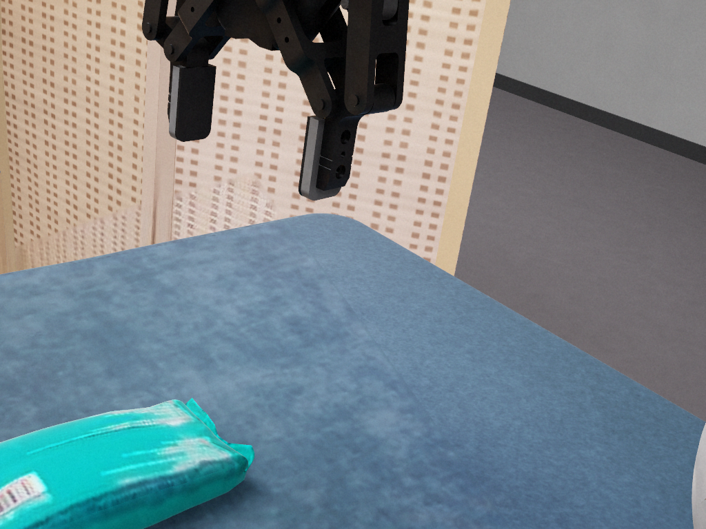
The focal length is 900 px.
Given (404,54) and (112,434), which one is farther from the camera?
(112,434)

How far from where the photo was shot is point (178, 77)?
438 mm

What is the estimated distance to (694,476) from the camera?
15.8 cm

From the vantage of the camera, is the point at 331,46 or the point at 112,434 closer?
the point at 331,46

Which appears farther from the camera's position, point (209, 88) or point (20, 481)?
point (20, 481)

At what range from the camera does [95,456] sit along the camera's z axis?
575mm

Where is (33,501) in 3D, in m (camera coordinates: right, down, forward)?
(-0.190, 0.141, 0.535)

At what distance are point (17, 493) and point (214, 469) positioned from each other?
0.124 metres

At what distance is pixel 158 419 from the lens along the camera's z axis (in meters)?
0.628

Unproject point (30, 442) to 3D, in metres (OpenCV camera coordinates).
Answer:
(-0.208, 0.115, 0.580)

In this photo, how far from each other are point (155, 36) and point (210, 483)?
0.985ft

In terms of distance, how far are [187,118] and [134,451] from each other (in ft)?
0.808

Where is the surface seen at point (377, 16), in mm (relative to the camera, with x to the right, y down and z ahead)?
(10, -98, 355)

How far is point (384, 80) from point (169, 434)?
335 mm

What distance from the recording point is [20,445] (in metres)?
0.576

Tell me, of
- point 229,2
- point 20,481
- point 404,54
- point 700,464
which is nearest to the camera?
point 700,464

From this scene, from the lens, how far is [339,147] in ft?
1.279

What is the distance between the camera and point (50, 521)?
0.528 meters

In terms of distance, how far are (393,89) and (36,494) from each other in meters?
0.337

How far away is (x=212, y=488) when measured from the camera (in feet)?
1.967

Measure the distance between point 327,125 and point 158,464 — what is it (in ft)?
0.972

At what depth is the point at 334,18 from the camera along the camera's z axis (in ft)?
1.299

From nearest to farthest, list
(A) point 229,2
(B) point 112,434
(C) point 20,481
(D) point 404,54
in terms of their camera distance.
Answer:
1. (D) point 404,54
2. (A) point 229,2
3. (C) point 20,481
4. (B) point 112,434
